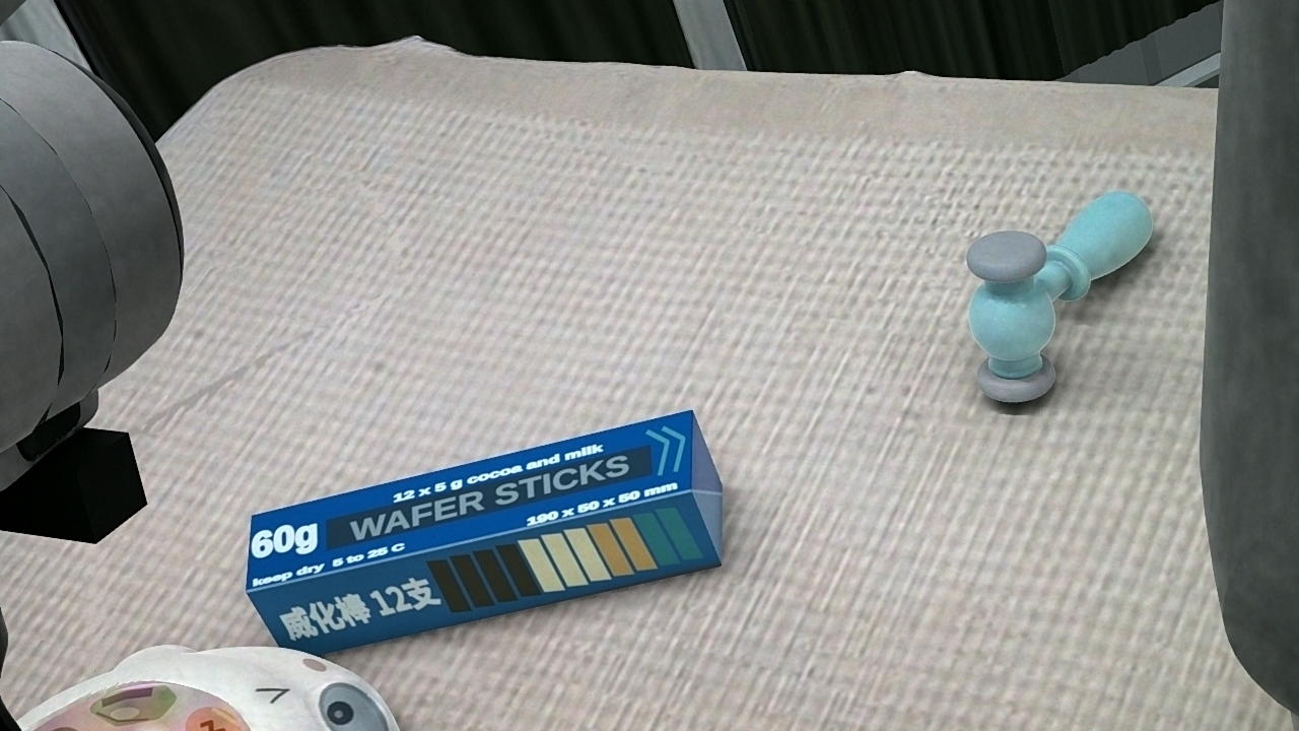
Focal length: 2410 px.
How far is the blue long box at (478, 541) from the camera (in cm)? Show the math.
Physical size ≈ 21.4 cm
Edge pixels: (248, 597), (721, 484)
Size in the image = √((721 - 248)² + (597 - 484)²) = 486 px
Depth = focal length × physical size / size in the image = 2410 × 21.4 / 486 = 106.1 cm
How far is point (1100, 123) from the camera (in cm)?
119.7
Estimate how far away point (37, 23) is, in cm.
164.7
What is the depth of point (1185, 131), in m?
1.174
